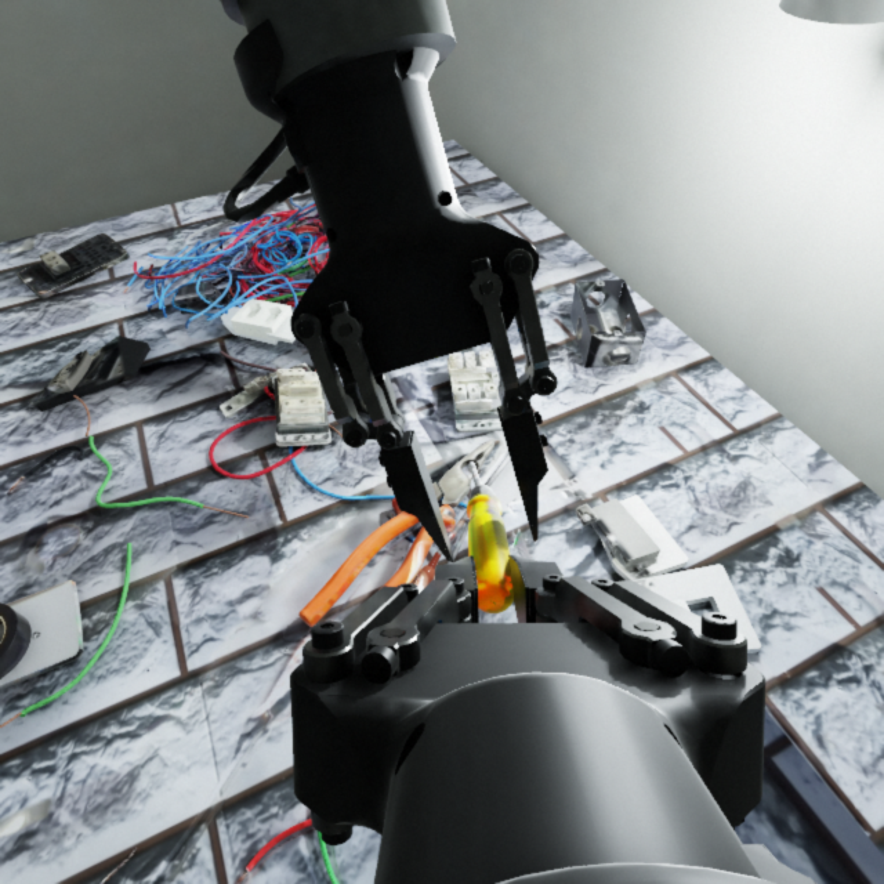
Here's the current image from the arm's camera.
(1) The orange handled pliers at (339, 580), left or right of the fingertips, and how much (inches)? Leave out the unit. Count right as positive.
Solution: -4.0
(2) Is the cream socket at (296, 388) at a distance of less than 25in from the tips of the gripper fingers? Write 1 for yes and 0 for no.
Solution: 1
(3) Vertical misalignment, gripper frame, to the dark metal wall box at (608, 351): how much and which way (inches)? Leave out the unit. Positive means up.
Solution: 4.3
(4) Along the gripper frame's vertical axis, how far is the orange handled pliers at (339, 580) from where the gripper points (inches)? Leave out the unit. Use signs: + is up.
Solution: -2.9
